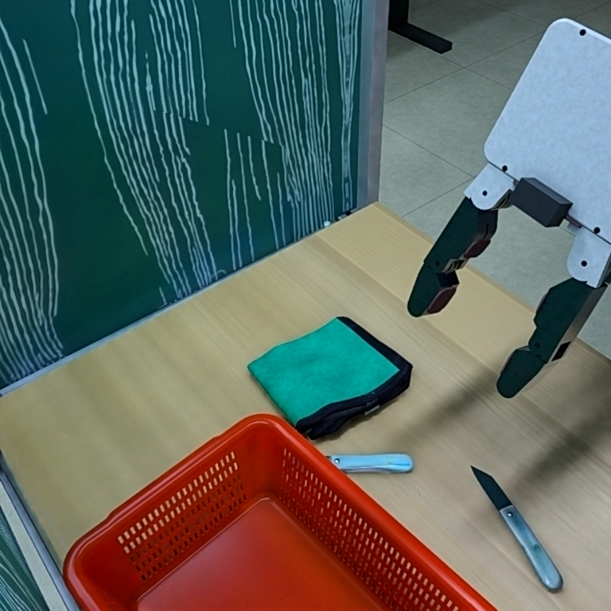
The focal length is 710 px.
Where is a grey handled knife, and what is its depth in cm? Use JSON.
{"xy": [534, 554], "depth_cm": 75.8}
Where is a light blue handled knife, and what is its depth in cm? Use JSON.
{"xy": [389, 465], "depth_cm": 84.1}
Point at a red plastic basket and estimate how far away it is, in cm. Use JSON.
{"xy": [268, 552], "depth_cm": 77.6}
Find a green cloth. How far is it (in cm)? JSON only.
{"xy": [322, 400], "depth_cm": 87.3}
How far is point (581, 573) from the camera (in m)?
0.754
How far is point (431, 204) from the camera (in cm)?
245.0
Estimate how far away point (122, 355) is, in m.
0.993
